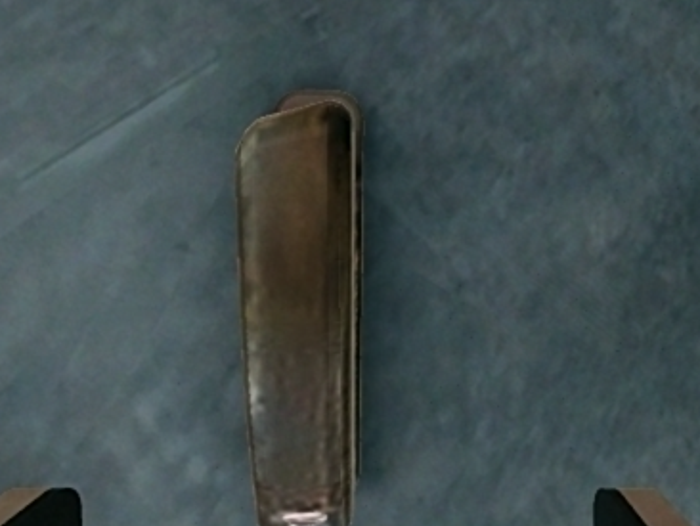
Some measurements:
Input: Need the closer of the spot at (x=586, y=253) and the spot at (x=264, y=438) to the camera.
Output: the spot at (x=264, y=438)
Input: Tell me if the spot at (x=427, y=410) is nearer to the camera than 30 centimetres.
Output: yes
Input: does the spot at (x=176, y=465) sit further than 9 centimetres away from the lens
Output: yes
Input: Estimate how far from the lens the spot at (x=500, y=412) is. Write numbers in words.
Output: seventeen centimetres
Input: Estimate the distance between the camera and the spot at (x=184, y=370). Write numbers in words.
Output: seventeen centimetres
